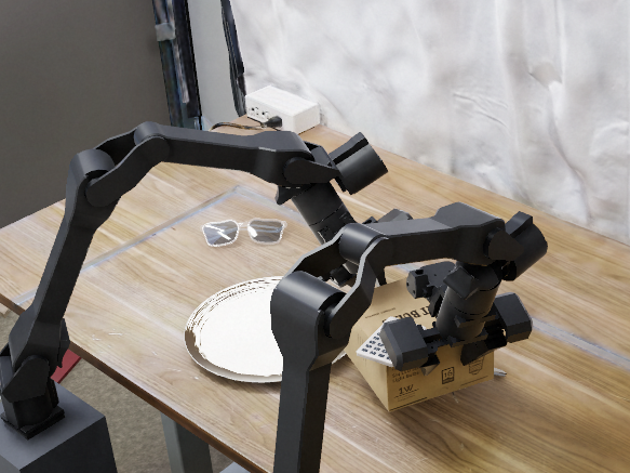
From where the picture was taken, the sunglasses at pixel [211, 233] is about 2.04 metres away.
From the lens, the spot at [472, 424] is about 1.62 metres away.
From the lens, the white power outlet box at pixel [298, 116] is about 2.34 metres away.
When the spot at [125, 457] and the spot at [294, 266] are compared by camera distance, the farther is the spot at [125, 457].
The spot at [438, 192] and the white power outlet box at pixel [298, 116] are 0.35 metres apart.
Measured from the camera, the spot at [21, 410] is 1.65 metres away.
Of the spot at [438, 192] and the spot at [511, 222], the one with the larger depth is the spot at [438, 192].
